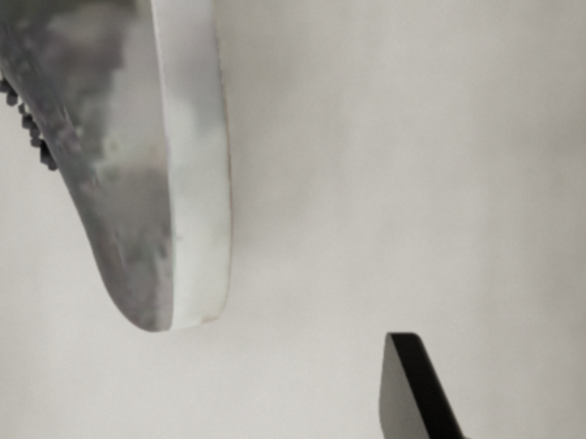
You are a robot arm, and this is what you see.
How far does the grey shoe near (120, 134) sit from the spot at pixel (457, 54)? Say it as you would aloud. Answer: one hundred fifty-four millimetres
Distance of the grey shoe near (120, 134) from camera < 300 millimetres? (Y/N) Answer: Y
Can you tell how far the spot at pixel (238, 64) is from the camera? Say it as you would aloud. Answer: three hundred ten millimetres
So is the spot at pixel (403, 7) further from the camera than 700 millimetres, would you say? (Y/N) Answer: N
